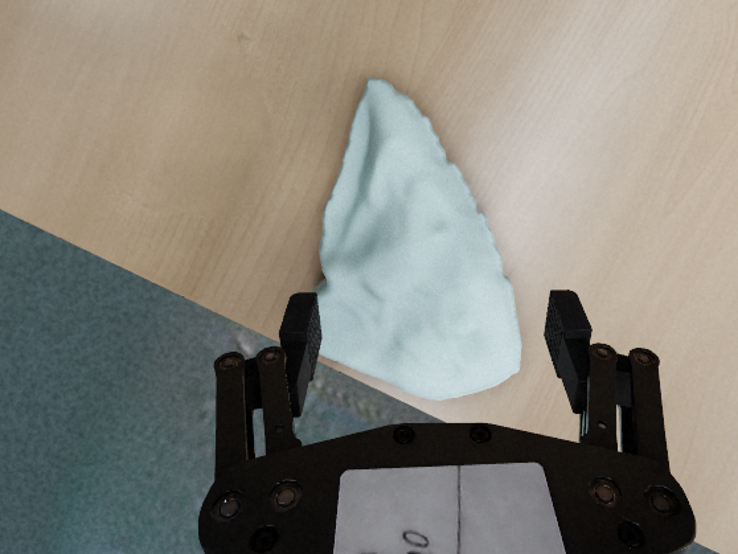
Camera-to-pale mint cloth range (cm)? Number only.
24.1
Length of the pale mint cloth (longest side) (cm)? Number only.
15.9
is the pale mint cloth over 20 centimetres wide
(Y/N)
N
